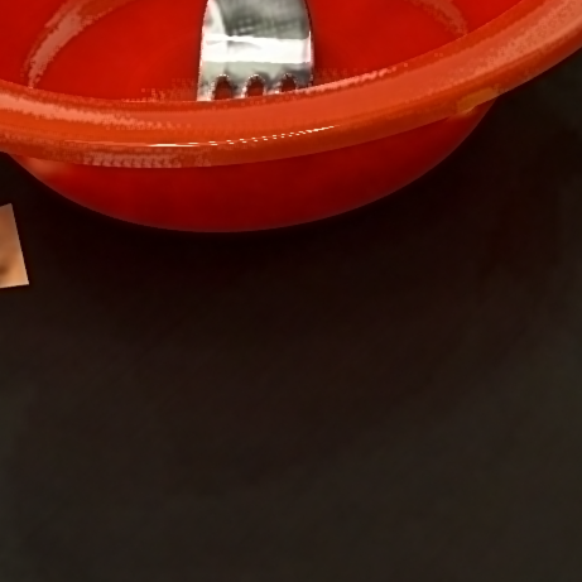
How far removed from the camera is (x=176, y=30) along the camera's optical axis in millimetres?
434

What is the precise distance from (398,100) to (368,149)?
0.032 meters

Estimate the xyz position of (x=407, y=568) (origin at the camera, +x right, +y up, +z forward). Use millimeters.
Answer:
(19, -46, 311)

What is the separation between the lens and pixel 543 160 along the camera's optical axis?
390mm

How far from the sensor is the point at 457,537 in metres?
0.315

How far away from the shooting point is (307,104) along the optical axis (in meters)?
0.321

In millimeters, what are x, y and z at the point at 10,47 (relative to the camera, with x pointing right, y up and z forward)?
(-63, 54, 424)

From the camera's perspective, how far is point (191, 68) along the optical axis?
0.421 m

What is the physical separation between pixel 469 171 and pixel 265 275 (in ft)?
0.167

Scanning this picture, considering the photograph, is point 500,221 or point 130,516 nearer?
point 130,516

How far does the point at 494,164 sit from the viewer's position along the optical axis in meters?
0.391

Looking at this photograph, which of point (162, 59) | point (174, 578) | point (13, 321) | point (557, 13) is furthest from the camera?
point (162, 59)

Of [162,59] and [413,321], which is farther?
[162,59]

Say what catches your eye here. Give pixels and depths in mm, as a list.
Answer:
- silver utensil [267, 25]: 413 mm

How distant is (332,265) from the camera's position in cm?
37.0

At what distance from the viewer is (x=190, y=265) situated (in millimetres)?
374

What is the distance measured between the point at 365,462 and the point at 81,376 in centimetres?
5.8
